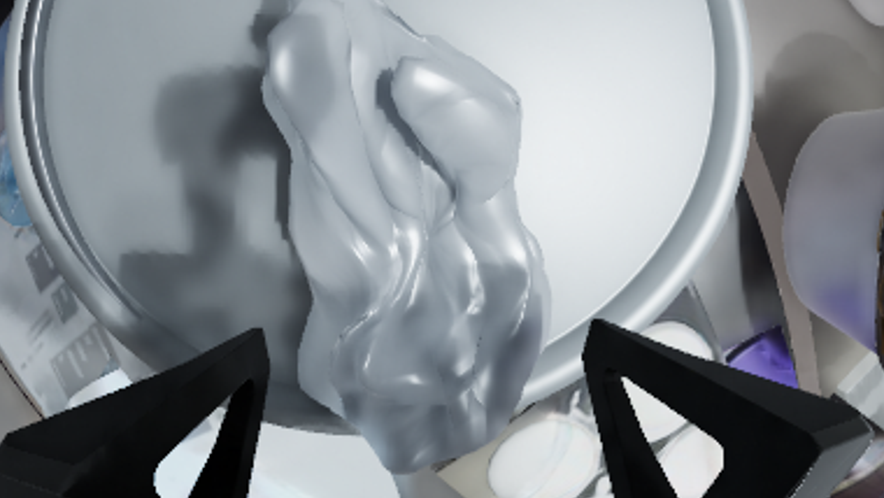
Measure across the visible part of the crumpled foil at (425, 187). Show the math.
Actual size ≈ 7.0 cm
Opposite edges: (289, 205), (516, 176)
Apparent size = √((516 − 289)² + (205 − 176)²) = 229 px
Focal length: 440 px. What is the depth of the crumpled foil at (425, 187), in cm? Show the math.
Distance = focal length × actual size ÷ apparent size = 440 × 7.0 ÷ 229 = 13.4 cm
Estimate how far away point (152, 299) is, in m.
0.19
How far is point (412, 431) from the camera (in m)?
0.14
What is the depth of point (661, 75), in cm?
16.3
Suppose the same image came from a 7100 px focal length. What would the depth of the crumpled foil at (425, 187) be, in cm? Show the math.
Distance = focal length × actual size ÷ apparent size = 7100 × 7.0 ÷ 229 = 217.0 cm
